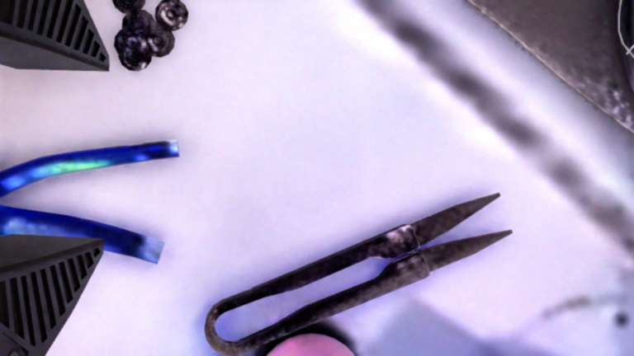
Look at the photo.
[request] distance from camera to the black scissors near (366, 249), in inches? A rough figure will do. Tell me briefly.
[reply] Its depth is about 9 inches.
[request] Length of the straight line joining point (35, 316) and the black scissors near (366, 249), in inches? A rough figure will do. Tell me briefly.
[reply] Around 4 inches.
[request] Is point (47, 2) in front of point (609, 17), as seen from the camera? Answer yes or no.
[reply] Yes.
